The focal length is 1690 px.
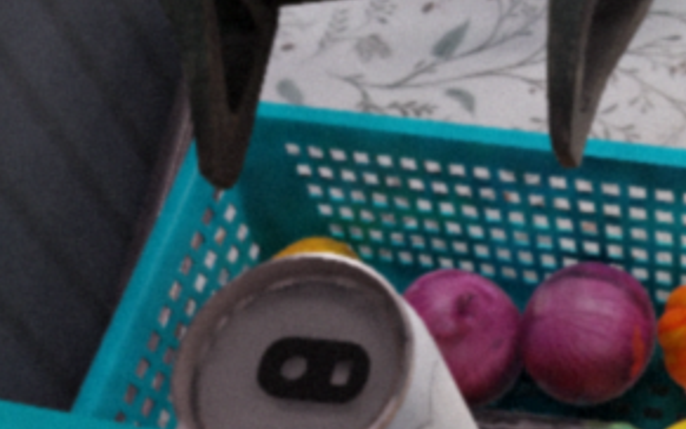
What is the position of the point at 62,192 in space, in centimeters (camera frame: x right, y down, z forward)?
(-16.4, -1.3, 98.8)

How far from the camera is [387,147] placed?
0.861 meters

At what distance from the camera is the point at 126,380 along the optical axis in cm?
83.2

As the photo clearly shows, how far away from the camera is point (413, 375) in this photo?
0.351 metres

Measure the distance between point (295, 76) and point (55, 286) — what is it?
198mm

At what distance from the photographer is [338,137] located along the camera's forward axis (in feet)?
2.859

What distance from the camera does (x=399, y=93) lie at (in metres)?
1.012

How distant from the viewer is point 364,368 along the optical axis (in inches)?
13.90

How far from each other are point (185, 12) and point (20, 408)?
0.490ft

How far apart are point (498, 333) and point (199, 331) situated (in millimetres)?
481

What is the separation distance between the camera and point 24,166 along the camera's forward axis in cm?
94.7

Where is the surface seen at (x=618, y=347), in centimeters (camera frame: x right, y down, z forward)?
(13.3, 6.4, 81.5)

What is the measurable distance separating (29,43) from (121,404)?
9.22 inches

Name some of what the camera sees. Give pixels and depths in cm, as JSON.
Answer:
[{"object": "purple vegetable", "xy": [576, 321], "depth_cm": 81.9}, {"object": "white drink can", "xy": [291, 357], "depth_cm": 36.1}]

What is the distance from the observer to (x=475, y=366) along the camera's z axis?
0.832 m
